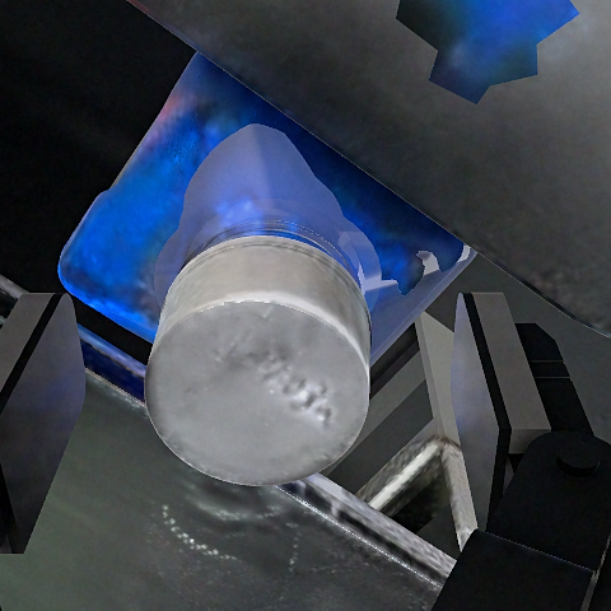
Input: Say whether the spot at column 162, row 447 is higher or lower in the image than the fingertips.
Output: lower
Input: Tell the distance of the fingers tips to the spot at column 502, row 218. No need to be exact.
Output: 2 inches
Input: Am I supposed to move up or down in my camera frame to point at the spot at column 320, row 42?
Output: up
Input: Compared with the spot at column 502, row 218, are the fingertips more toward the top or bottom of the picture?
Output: bottom
